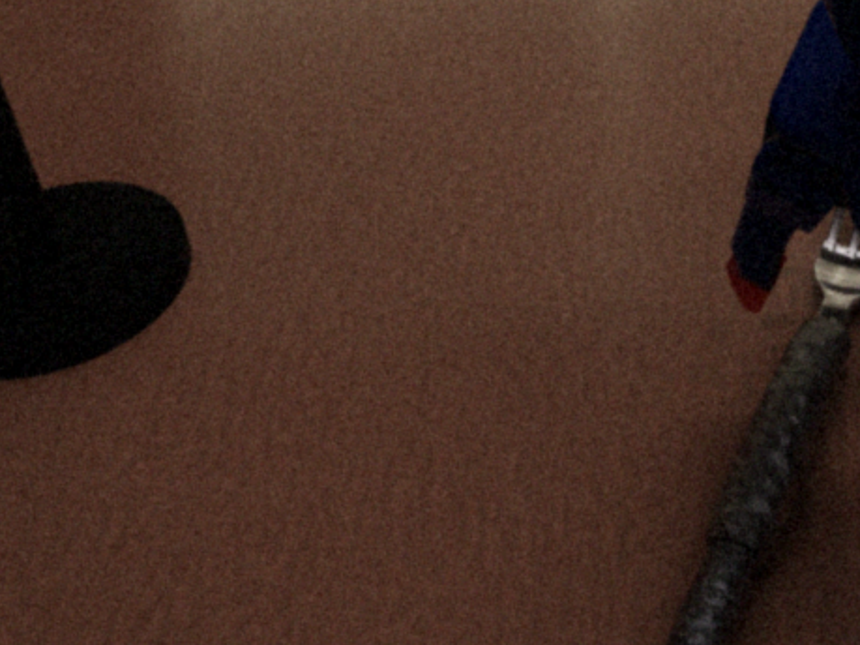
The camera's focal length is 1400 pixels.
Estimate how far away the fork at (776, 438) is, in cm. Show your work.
Real size ~ 1.9 cm
Edge pixels: (747, 426), (813, 453)
Apparent size = sqrt((813 - 747)**2 + (453 - 426)**2) = 71 px
Distance from the camera = focal length * real size / apparent size = 1400 * 1.9 / 71 = 37.5 cm
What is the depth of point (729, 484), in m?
0.376
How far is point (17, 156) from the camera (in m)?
0.469
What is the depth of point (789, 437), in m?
0.384
